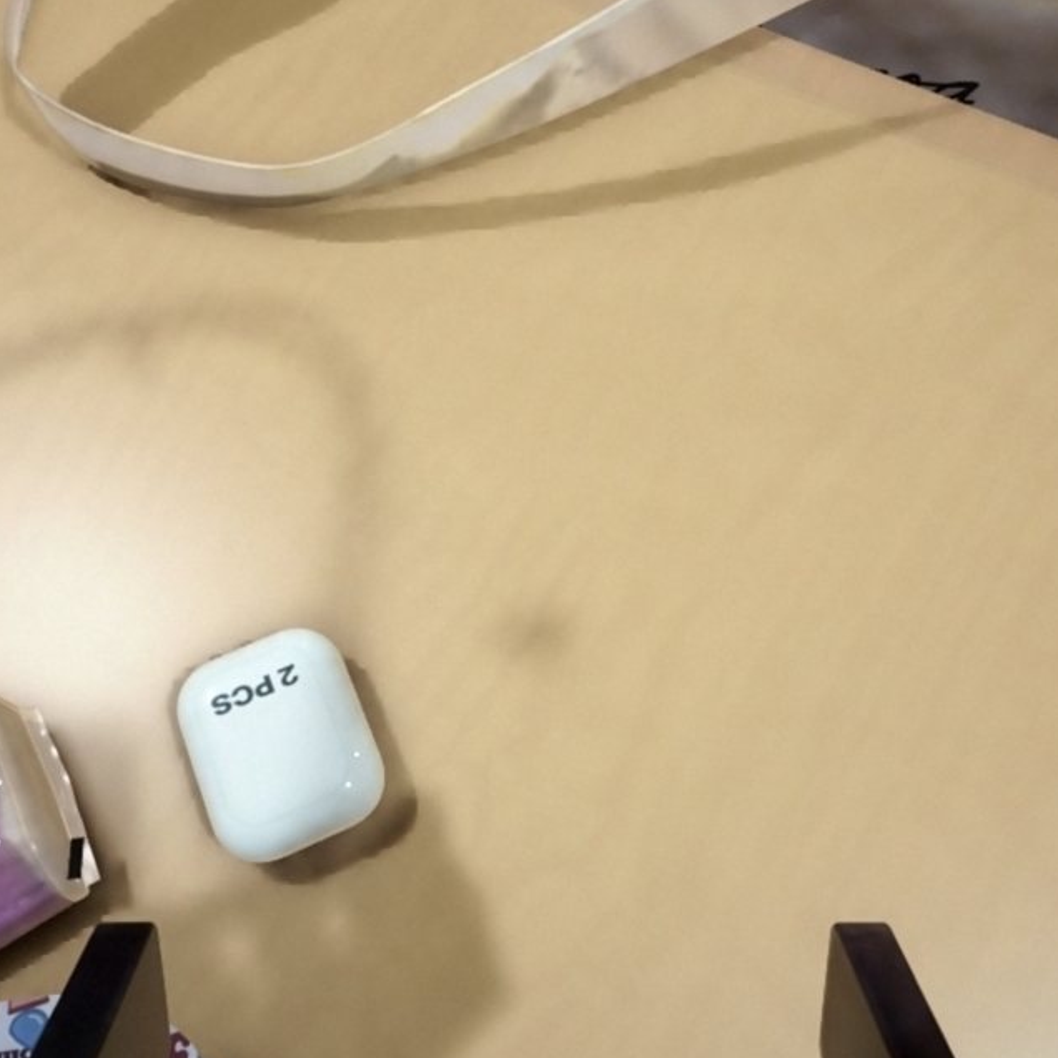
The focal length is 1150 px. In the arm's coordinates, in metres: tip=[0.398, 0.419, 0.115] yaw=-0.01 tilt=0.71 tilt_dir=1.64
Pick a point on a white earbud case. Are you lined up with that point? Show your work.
White earbud case: pixel (293, 729)
Going straight down, the gripper lands at: (529, 948)
Offset right in the image: about -0.056 m
Offset up in the image: about 0.049 m
Image right, in the arm's axes = (cos(yaw), sin(yaw)) = (cos(-0.01), sin(-0.01)) = (1.000, -0.010)
Image up, in the arm's axes = (-sin(yaw), cos(yaw)) = (0.010, 1.000)
Move = offset right * image right + offset up * image up = -0.056 * (1.000, -0.010) + 0.049 * (0.010, 1.000) = (-0.056, 0.050) m
Target = tip + move = (0.398, 0.419) + (-0.056, 0.050) = (0.342, 0.469) m
Length of the move = sqrt((-0.056)^2 + 0.050^2) = 0.075 m
Lined up (within 0.02 m)? 0.075 >= 0.02, so no
